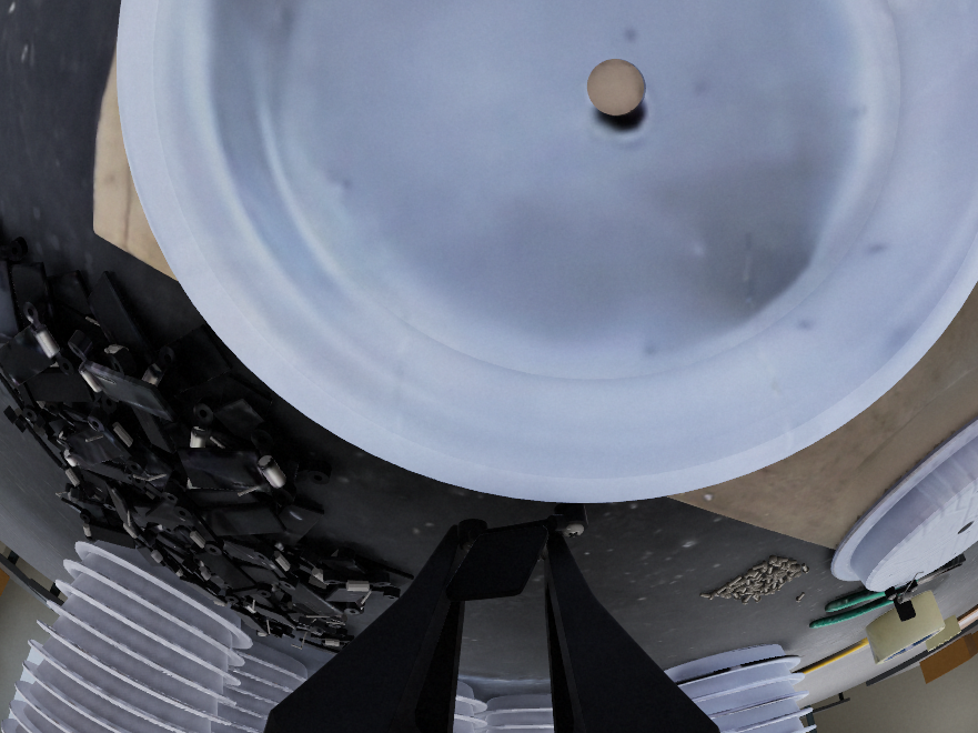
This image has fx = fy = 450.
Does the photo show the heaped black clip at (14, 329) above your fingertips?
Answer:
Yes.
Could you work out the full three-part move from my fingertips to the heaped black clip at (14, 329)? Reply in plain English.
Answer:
Your fingertips get to the heaped black clip at (14, 329) if you move the hand 7.6 in left, 2.6 in up and 0.2 in forward.
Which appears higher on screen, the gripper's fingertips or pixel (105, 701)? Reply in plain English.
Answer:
The gripper's fingertips are higher in the image.
